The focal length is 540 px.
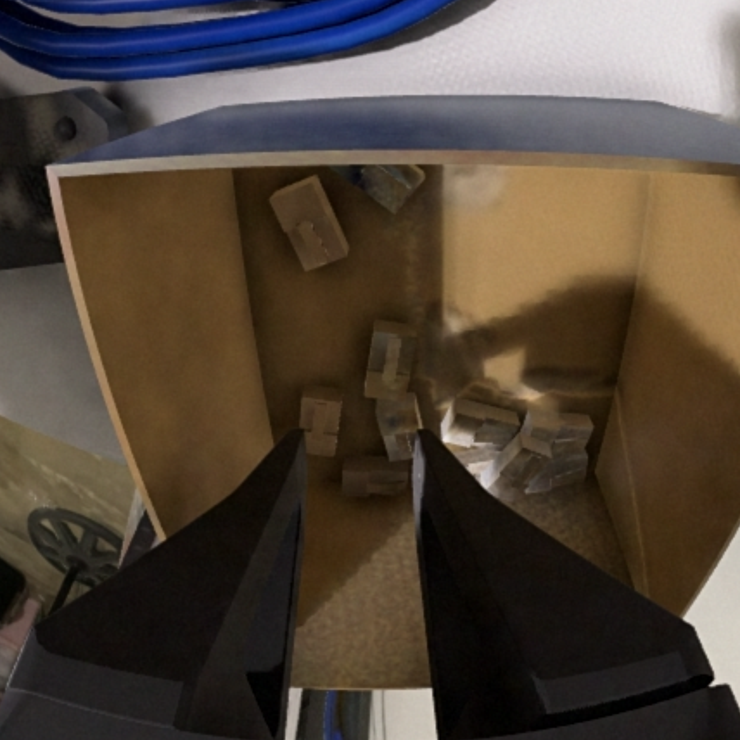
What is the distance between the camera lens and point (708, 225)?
0.322ft

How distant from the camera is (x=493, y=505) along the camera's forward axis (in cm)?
7.9

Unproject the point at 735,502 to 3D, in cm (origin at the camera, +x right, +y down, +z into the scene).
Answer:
(7.3, 3.0, 9.1)

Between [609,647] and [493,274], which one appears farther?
[493,274]

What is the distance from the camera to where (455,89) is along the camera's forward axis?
11.7cm

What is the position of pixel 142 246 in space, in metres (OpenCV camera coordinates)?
(-0.038, -0.019, 0.083)

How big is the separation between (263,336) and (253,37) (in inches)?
3.30

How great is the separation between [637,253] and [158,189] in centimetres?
12.3

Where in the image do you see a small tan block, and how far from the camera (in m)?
[377, 384], 0.153 m

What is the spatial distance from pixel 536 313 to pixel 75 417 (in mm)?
167

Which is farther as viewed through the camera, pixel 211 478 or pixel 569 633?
pixel 211 478

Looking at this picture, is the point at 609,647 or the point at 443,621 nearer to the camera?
the point at 609,647

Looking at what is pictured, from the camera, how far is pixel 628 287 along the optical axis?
0.143 m

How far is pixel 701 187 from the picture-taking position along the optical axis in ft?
0.323

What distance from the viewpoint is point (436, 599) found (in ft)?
0.319

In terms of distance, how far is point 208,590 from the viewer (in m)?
0.057

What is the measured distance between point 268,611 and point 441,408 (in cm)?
9.0

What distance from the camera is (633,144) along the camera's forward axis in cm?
5.9
